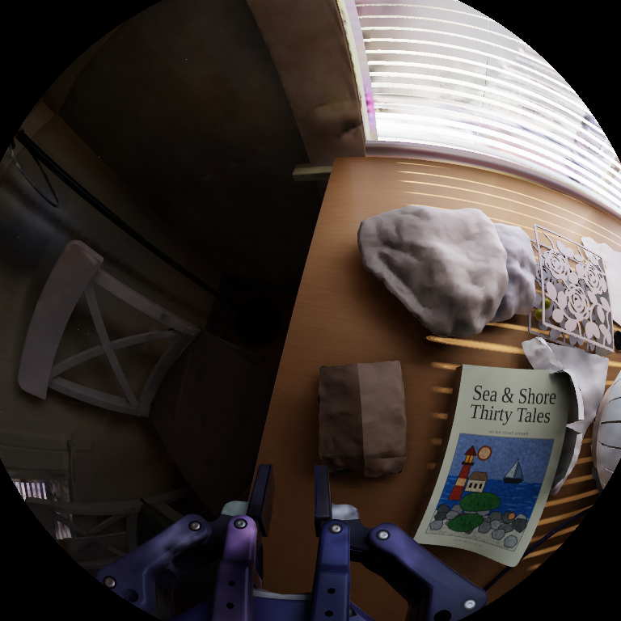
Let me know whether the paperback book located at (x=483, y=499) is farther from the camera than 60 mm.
Yep

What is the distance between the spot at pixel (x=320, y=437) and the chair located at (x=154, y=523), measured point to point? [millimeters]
829 mm

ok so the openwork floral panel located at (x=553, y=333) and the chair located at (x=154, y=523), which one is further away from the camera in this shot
The chair

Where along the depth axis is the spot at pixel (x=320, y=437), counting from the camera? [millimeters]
201 mm

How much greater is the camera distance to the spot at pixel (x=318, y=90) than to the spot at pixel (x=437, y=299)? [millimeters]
55 mm

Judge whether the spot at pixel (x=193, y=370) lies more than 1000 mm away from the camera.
Nope

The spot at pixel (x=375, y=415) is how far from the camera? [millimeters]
189 mm

